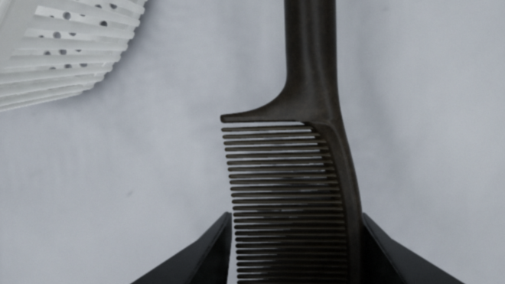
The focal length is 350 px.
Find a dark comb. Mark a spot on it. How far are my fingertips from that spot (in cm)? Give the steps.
Where the fingertips would meet: at (295, 243), depth ~ 15.0 cm
Dark comb: at (315, 258), depth ~ 13.7 cm
Forward = object depth - fingertip depth = 13.7 - 15.0 = -1.3 cm
Right of the fingertips ~ 0.8 cm
Down from the fingertips ~ 0.2 cm
Straight-line distance = sqrt(forward**2 + right**2 + down**2) = sqrt((-1.3)**2 + 0.8**2 + 0.2**2) = 1.5 cm
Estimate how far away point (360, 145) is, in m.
0.194
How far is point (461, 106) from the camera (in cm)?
19.2
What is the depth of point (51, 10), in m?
0.178
